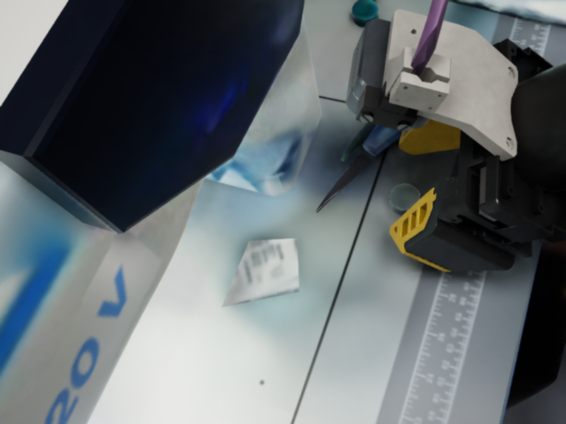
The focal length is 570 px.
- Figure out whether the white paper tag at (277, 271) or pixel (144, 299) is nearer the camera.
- pixel (144, 299)
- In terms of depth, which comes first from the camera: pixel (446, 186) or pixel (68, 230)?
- pixel (68, 230)
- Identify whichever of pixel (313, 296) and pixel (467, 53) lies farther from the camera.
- pixel (313, 296)
